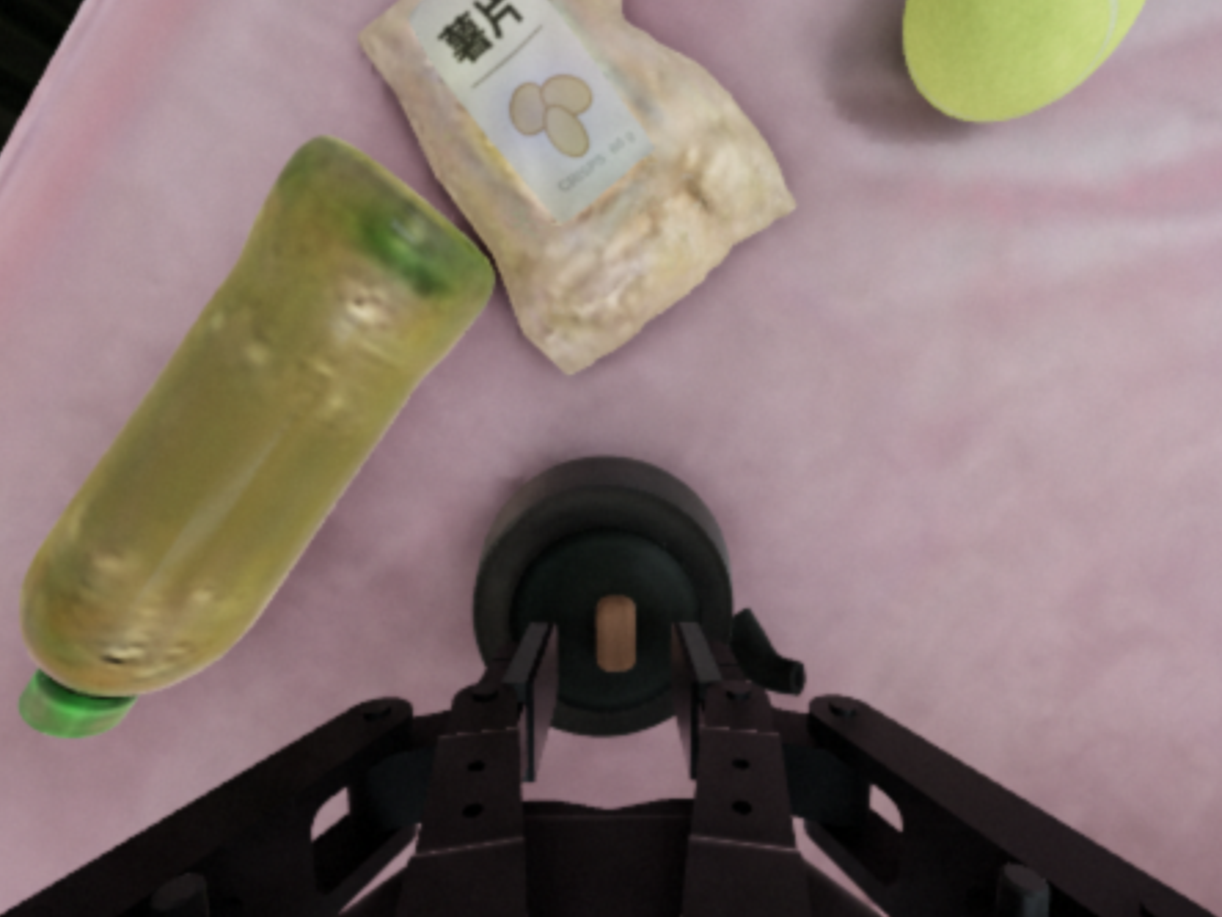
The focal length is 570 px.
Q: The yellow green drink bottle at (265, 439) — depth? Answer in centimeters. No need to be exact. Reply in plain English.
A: The range from the camera to the yellow green drink bottle at (265, 439) is 16 cm.
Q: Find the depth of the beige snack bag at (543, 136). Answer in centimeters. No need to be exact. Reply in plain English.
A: The range from the camera to the beige snack bag at (543, 136) is 19 cm.
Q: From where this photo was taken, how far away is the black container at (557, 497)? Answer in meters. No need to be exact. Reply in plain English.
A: The camera sees the black container at (557, 497) at a depth of 0.18 m.
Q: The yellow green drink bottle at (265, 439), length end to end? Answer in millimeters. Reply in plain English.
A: The longest measurement of the yellow green drink bottle at (265, 439) is around 182 mm.
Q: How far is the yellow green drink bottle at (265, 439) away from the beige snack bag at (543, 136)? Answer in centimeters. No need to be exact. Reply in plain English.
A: A straight line from the yellow green drink bottle at (265, 439) to the beige snack bag at (543, 136) would be 13 cm long.
